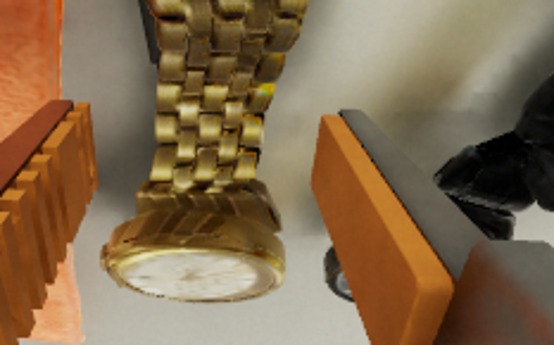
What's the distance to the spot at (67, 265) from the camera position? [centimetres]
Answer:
The depth is 13.9 cm.
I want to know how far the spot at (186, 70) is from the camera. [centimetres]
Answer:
7.0 cm.
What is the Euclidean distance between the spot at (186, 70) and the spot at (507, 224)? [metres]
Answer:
It's about 0.087 m.
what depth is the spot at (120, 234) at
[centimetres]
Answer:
The camera is 9.4 cm from the spot at (120, 234).
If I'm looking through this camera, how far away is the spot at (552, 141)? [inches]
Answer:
About 4.1 in from the camera.
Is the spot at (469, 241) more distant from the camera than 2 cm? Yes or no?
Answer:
Yes.
